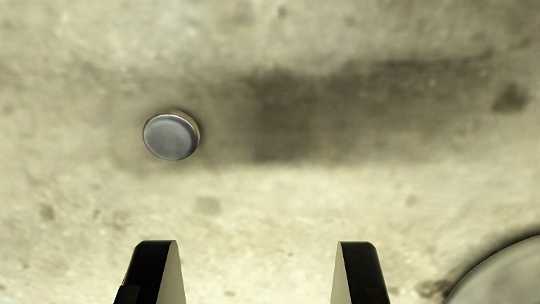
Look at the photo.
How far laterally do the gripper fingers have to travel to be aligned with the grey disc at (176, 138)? 0.9 in left
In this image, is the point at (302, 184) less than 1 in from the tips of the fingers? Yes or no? no
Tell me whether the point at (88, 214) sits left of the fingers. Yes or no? yes
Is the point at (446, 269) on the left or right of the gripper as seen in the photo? right
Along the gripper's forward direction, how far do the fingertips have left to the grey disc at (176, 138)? 1.9 in
